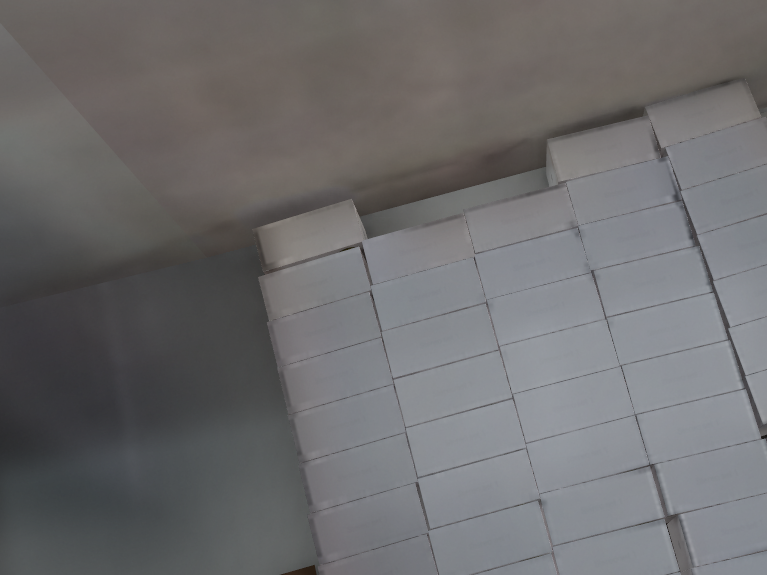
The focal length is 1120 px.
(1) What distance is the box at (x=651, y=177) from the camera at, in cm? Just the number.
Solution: 107.7
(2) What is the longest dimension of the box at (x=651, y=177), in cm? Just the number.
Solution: 10.2
